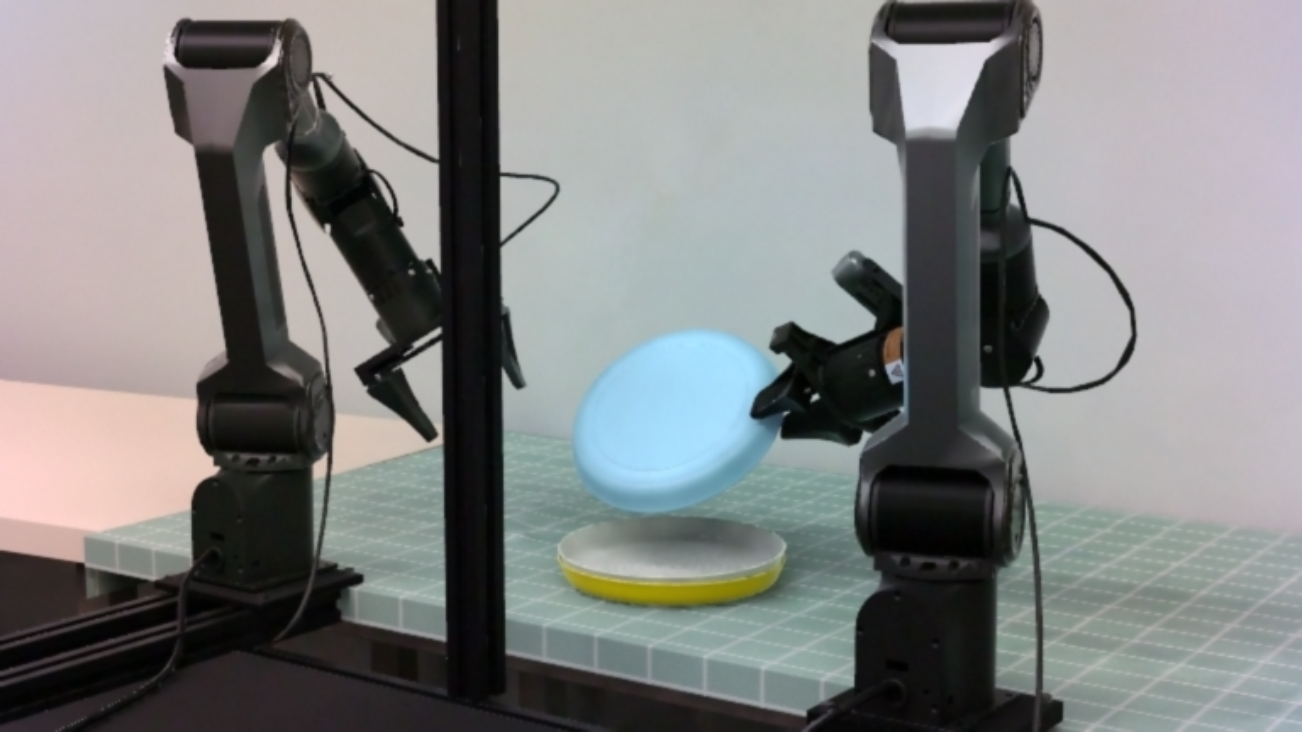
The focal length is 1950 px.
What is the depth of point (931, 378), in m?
1.17
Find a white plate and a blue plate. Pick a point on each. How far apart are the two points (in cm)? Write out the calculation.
White plate: pixel (687, 554), depth ~ 160.9 cm
Blue plate: pixel (677, 388), depth ~ 157.7 cm
Offset across the image ~ 13.8 cm
Depth offset = 160.9 - 157.7 = 3.2 cm
Distance = sqrt(offset across the image**2 + depth offset**2) = sqrt(13.8**2 + 3.2**2) = 14.2 cm
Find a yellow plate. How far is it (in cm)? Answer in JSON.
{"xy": [614, 587], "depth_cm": 149.7}
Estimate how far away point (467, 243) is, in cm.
132.0
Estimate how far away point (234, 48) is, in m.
1.44
